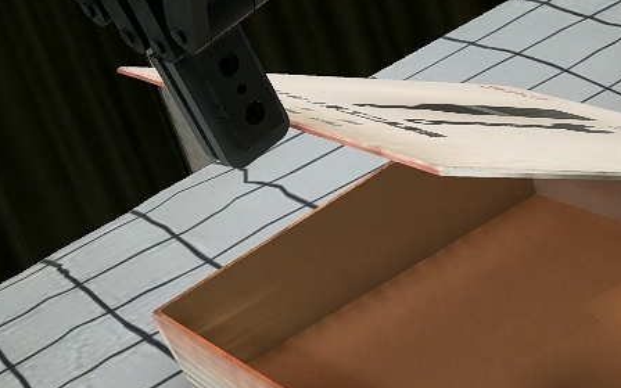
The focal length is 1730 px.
### What distance separates pixel (514, 240) from the camera?
(A) 64 mm
(B) 139 mm
(C) 653 mm
(D) 301 mm
C

### What distance separates pixel (45, 197) from the camera?
(A) 1189 mm
(B) 2197 mm
A

### What distance separates pixel (600, 189) from the camera?
(A) 4155 mm
(B) 2231 mm
(C) 643 mm
(D) 1198 mm
C

### What distance separates pixel (369, 284) from the camera?
(A) 1282 mm
(B) 653 mm
B

### What distance separates pixel (74, 46) from the camera?
(A) 676 mm
(B) 360 mm
(C) 1268 mm
C

### What distance separates pixel (139, 128) from the camera?
(A) 1345 mm
(B) 694 mm
A

### What's the z-distance of pixel (538, 374) from the camera?
(A) 180 mm
(B) 319 mm
(C) 1001 mm
(D) 566 mm
D

